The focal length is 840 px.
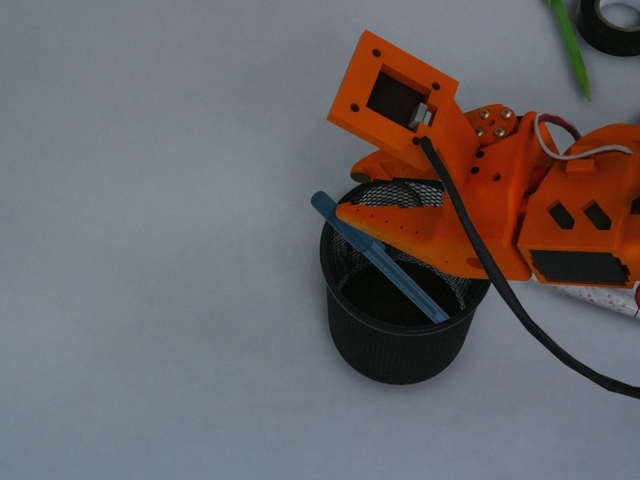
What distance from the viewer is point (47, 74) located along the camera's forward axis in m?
0.618

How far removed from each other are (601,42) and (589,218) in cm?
33.0

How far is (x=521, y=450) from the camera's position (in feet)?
1.594

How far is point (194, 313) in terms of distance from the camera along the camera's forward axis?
529 millimetres

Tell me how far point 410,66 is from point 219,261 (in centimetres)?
24.7

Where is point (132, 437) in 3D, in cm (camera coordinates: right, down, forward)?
(-11.1, 11.7, 49.4)

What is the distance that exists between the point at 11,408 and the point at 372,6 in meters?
0.384

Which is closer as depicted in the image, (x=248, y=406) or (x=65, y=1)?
(x=248, y=406)

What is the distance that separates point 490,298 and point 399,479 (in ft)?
0.419

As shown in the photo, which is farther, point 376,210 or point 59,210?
point 59,210

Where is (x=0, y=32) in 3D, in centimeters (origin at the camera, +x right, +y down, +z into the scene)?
(-24.5, -15.9, 63.8)

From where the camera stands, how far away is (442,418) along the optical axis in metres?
0.495

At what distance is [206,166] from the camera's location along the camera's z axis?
0.579 metres

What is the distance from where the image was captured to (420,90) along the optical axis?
33.9cm

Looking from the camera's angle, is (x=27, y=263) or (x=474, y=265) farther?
(x=27, y=263)

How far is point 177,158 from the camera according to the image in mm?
582

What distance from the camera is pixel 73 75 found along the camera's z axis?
0.617 metres
